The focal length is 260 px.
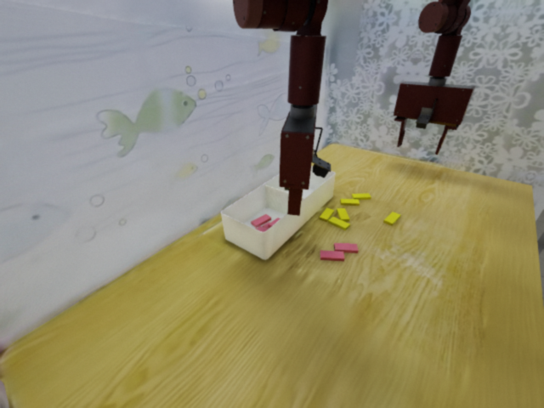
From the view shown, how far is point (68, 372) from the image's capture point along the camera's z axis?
35.0 cm

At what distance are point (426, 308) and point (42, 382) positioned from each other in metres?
0.549

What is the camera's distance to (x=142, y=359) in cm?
36.1

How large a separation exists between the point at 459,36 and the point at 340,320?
2.164 feet

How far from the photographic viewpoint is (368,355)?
35.5 cm

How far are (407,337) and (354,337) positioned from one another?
0.074 meters

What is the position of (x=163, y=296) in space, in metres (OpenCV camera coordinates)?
(-0.186, 0.158, 0.448)

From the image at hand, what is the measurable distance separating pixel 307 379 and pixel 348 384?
0.169ft

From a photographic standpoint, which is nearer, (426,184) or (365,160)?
(426,184)

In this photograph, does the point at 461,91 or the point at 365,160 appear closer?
the point at 461,91

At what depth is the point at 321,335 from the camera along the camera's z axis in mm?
381

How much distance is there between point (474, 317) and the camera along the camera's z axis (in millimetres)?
396

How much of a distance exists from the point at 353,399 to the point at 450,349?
0.158 metres

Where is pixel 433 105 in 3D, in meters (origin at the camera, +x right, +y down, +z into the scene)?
(0.404, -0.245, 0.652)

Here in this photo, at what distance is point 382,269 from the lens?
483mm

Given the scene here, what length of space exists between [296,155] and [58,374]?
43.1 centimetres

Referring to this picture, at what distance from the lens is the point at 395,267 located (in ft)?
1.592

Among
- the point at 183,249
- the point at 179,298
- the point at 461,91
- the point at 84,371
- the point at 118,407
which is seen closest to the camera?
the point at 118,407

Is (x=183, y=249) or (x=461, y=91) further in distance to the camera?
(x=461, y=91)

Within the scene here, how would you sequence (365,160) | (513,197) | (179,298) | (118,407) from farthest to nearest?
1. (365,160)
2. (513,197)
3. (179,298)
4. (118,407)

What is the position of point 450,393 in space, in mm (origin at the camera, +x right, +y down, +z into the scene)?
(215, 229, 315)

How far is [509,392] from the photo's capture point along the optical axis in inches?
12.38

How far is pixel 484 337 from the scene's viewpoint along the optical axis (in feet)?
1.217
